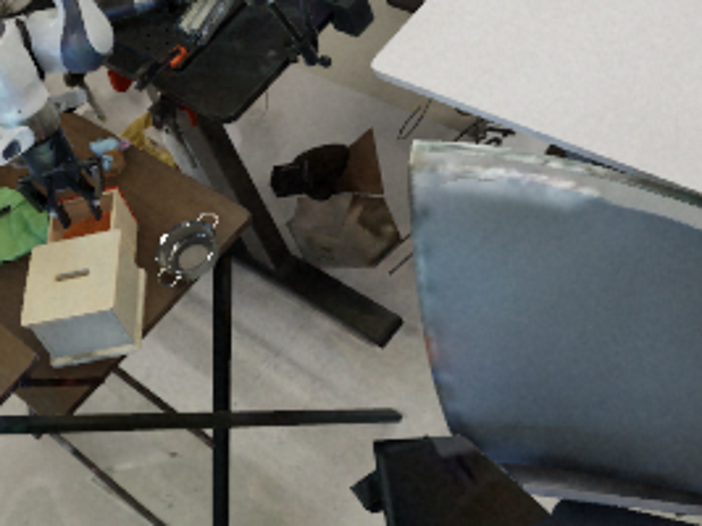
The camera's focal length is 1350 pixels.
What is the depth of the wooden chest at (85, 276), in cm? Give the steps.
Actual size ≈ 18.9 cm
Opposite edges: (26, 286), (144, 268)
Size in pixels = sqrt((144 - 26)^2 + (286 - 268)^2) = 119 px
Distance from the camera = focal length * actual size / size in pixels = 1350 * 18.9 / 119 = 214.4 cm
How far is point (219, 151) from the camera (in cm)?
257.7
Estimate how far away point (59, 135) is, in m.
2.010
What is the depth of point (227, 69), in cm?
223.2
